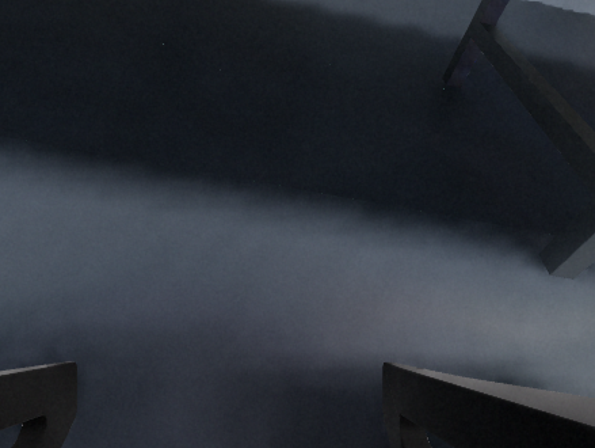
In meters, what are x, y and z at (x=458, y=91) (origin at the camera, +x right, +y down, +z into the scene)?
(0.407, -0.341, 1.034)

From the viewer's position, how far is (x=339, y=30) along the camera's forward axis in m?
1.14

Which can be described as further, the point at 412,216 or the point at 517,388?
the point at 412,216

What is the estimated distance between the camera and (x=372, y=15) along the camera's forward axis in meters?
1.28

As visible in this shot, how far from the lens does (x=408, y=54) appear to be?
3.691 feet

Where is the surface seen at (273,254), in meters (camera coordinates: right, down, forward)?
(-0.034, 0.035, 0.564)

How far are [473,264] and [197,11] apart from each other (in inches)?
35.02

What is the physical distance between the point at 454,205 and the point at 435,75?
20.08 inches

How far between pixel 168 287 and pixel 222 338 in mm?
88

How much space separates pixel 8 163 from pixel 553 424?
669 mm

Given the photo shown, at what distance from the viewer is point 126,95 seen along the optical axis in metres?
0.71

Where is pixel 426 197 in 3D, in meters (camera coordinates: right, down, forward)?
(0.217, -0.052, 0.721)

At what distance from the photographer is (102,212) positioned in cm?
53.9

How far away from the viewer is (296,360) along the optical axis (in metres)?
0.48

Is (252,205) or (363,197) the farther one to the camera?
(363,197)

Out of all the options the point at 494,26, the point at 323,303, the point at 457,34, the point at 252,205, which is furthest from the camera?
the point at 457,34

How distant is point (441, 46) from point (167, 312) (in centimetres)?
114.3

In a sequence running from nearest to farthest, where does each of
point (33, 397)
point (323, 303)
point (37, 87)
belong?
point (33, 397), point (323, 303), point (37, 87)

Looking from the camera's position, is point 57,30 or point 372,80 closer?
point 57,30

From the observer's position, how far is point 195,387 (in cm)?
43.7

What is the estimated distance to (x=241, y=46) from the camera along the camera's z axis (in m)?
0.94

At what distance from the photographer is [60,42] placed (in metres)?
0.77

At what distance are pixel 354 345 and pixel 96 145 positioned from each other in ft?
1.52
